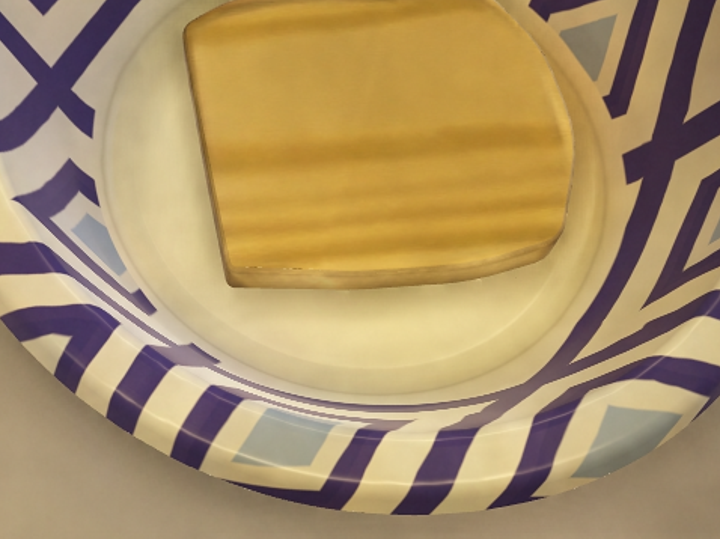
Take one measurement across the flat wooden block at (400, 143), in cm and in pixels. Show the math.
Physical span ≈ 7.3 cm
Opposite edges: (198, 143), (575, 143)
Span in pixels = 575 − 198 = 377 px
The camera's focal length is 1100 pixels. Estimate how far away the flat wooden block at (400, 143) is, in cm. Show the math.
Depth = focal length × physical span / span in pixels = 1100 × 7.3 / 377 = 21.3 cm
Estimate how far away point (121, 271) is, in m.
0.19
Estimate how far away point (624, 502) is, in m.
0.19
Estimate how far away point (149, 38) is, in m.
0.22
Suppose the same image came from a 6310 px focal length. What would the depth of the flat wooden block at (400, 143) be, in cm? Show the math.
Depth = focal length × physical span / span in pixels = 6310 × 7.3 / 377 = 122.2 cm
